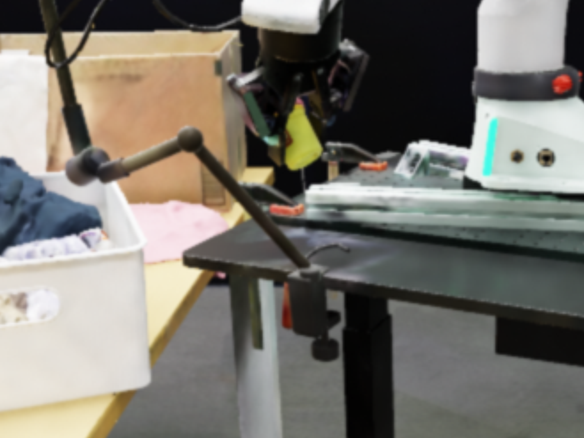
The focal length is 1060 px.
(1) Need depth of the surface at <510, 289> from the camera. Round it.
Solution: roughly 117 cm
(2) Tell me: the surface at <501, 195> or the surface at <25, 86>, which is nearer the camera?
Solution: the surface at <501, 195>
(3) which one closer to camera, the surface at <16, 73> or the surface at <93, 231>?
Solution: the surface at <93, 231>
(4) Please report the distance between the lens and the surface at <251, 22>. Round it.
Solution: roughly 89 cm
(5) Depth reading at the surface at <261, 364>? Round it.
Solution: roughly 216 cm
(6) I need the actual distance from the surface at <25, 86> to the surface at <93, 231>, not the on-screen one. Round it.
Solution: roughly 54 cm
